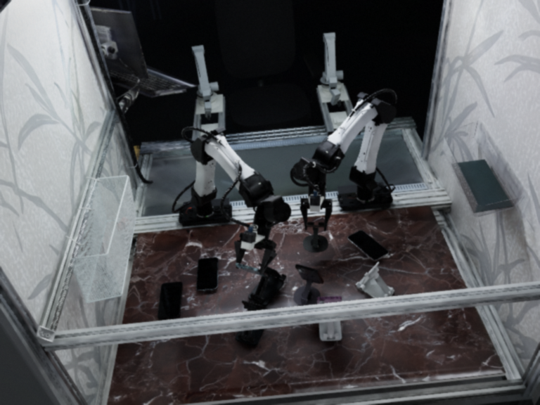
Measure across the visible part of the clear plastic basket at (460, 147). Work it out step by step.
Real size ≈ 13.5 cm
Edge pixels: (457, 180), (501, 160)
Size in the image = sqrt((501 - 457)^2 + (180 - 160)^2) = 48 px
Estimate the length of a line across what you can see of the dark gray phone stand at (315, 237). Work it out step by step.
Real size ≈ 9.1 cm
Edge pixels: (315, 225), (315, 252)
Size in the image = 252 - 225 = 27 px
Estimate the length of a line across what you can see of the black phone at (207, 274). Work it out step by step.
Real size ≈ 7.2 cm
Edge pixels: (197, 274), (217, 274)
Size in the image = 217 - 197 = 20 px
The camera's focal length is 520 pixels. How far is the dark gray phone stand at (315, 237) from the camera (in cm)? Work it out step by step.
Depth = focal length * real size / size in the image = 520 * 9.1 / 27 = 175.3 cm
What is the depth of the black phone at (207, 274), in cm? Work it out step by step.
Depth = focal length * real size / size in the image = 520 * 7.2 / 20 = 187.2 cm
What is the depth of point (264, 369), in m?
1.477
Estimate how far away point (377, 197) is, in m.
1.961
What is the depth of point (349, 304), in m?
1.147
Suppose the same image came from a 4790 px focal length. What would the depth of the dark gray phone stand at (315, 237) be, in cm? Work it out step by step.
Depth = focal length * real size / size in the image = 4790 * 9.1 / 27 = 1614.4 cm
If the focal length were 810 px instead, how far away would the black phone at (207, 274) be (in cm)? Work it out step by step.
Depth = focal length * real size / size in the image = 810 * 7.2 / 20 = 291.6 cm
